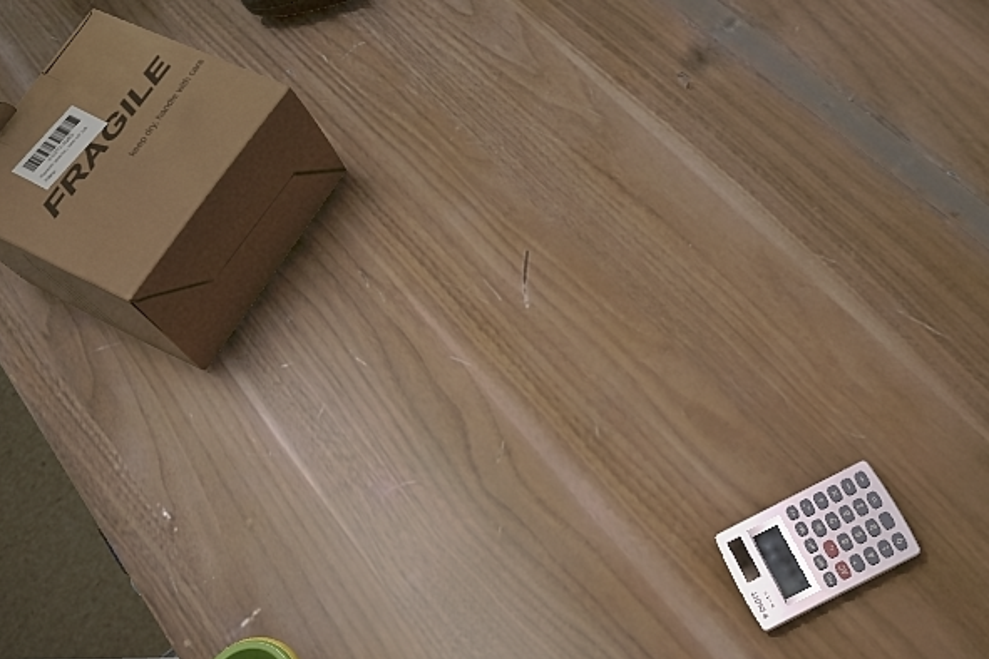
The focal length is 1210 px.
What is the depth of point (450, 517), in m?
0.643
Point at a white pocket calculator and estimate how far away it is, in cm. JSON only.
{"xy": [810, 559], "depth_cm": 59.0}
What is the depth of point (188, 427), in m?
0.697
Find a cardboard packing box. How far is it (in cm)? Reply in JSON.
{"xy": [230, 169], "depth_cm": 66.1}
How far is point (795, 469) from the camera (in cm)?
61.9
